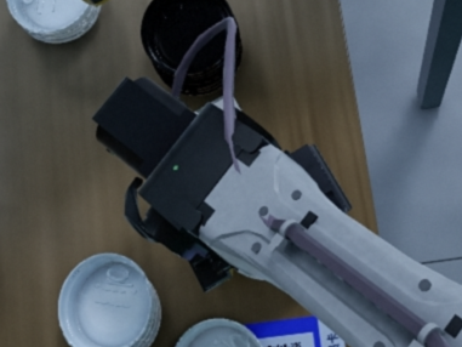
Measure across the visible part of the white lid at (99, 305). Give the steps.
Real size ≈ 7.9 cm
Edge pixels: (58, 305), (152, 305)
Apparent size = 152 - 58 = 94 px
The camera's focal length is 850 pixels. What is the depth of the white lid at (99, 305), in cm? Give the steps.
Distance = focal length * real size / apparent size = 850 * 7.9 / 94 = 71.4 cm
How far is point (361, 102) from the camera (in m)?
1.84
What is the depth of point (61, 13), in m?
0.78
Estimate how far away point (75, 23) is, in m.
0.77
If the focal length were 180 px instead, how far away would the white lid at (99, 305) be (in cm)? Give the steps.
Distance = focal length * real size / apparent size = 180 * 7.9 / 94 = 15.1 cm
